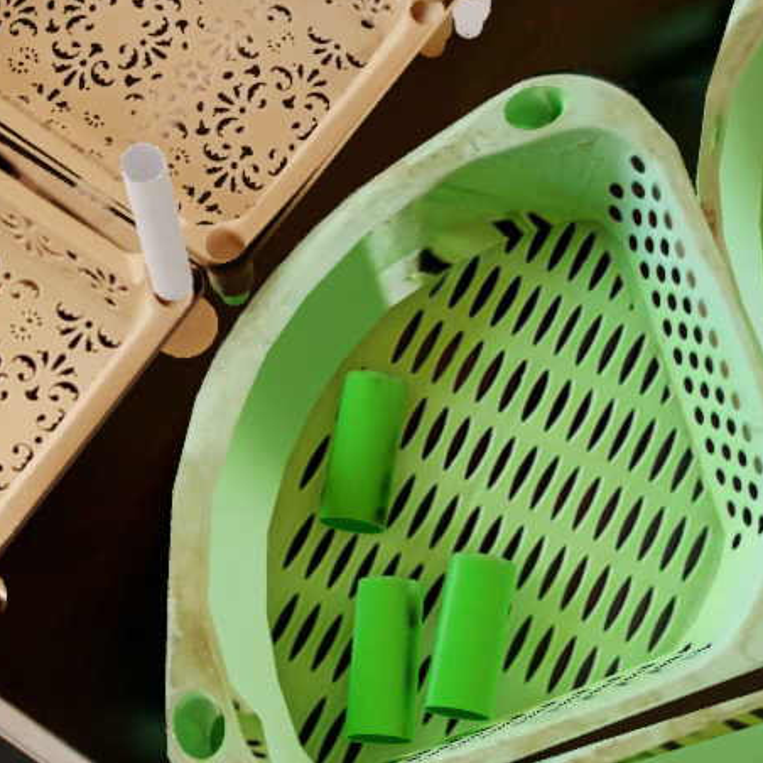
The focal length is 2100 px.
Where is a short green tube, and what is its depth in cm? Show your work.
Position in the image: (466, 605)
Endpoints: (456, 718), (483, 553)
Apparent span = sqrt((483 - 456)^2 + (718 - 553)^2) = 167 px
Actual span: about 7.8 cm
Depth = focal length * actual span / apparent span = 2100 * 7.8 / 167 = 98.1 cm
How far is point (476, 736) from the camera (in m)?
0.94
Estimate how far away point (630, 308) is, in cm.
104.3
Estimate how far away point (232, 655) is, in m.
0.93
